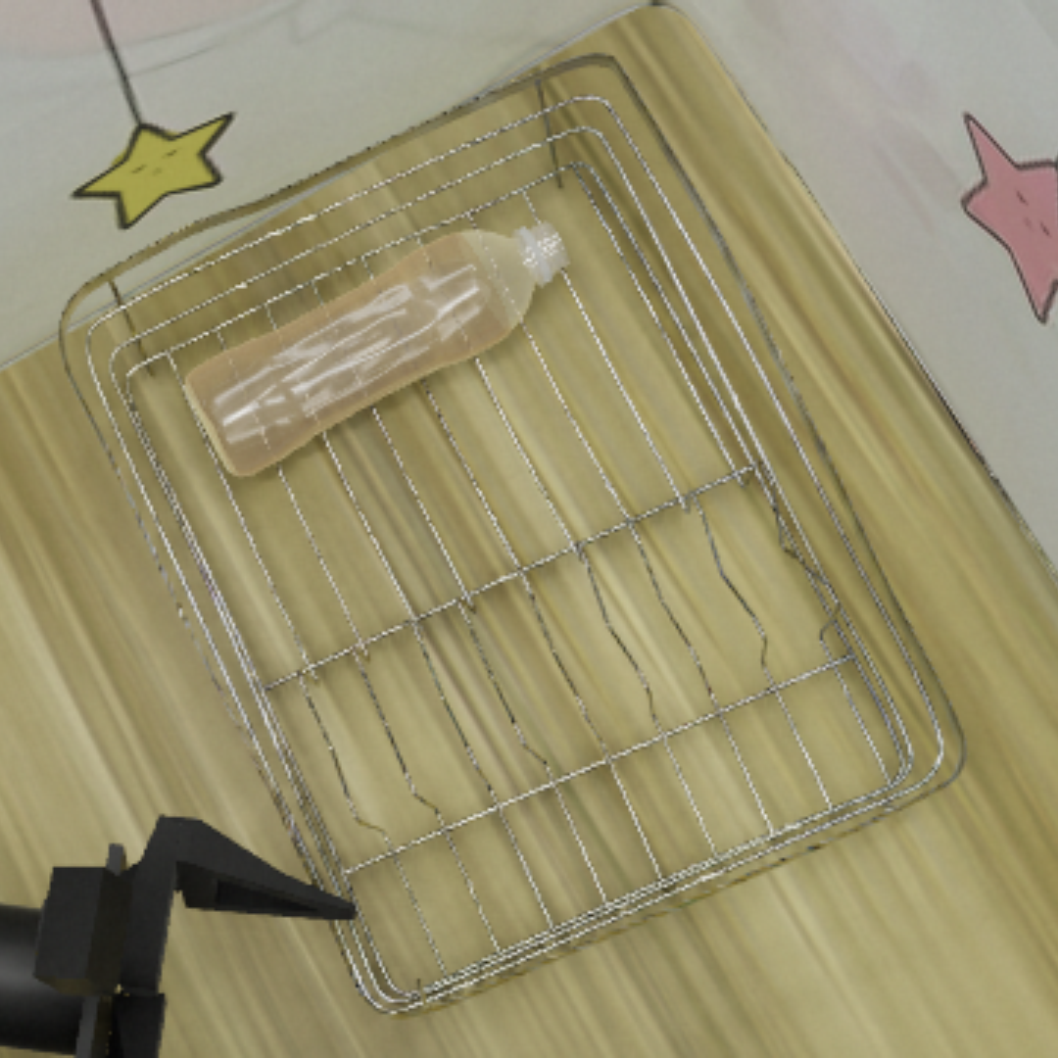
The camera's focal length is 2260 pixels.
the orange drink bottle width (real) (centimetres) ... 5.5
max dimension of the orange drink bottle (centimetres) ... 20.5
